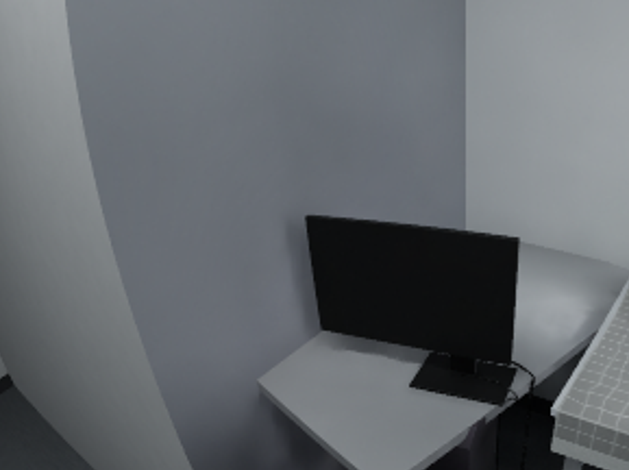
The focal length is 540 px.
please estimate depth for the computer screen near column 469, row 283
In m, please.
Approximately 1.050 metres

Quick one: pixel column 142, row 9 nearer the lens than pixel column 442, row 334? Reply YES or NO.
YES

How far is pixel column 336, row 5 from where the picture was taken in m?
Approximately 1.256 metres

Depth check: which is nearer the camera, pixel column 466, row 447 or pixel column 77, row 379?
Pixel column 466, row 447

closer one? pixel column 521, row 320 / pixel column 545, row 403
Pixel column 521, row 320

